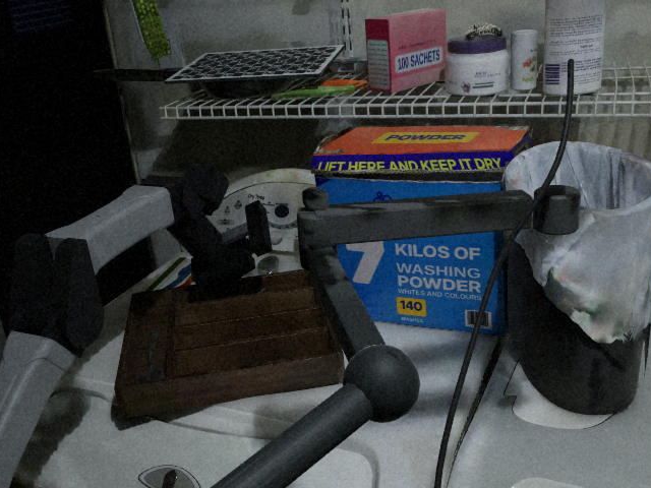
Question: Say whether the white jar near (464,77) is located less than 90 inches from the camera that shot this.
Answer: yes

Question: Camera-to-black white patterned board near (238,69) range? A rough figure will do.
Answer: about 53 inches

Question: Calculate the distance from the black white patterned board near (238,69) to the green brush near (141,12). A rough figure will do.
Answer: about 8 inches

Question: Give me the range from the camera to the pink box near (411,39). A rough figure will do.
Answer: about 50 inches

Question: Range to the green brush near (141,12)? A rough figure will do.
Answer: about 50 inches

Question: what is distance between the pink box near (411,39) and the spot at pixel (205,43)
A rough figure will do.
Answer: about 23 inches

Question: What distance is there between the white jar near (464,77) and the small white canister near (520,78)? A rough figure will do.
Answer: about 4 inches

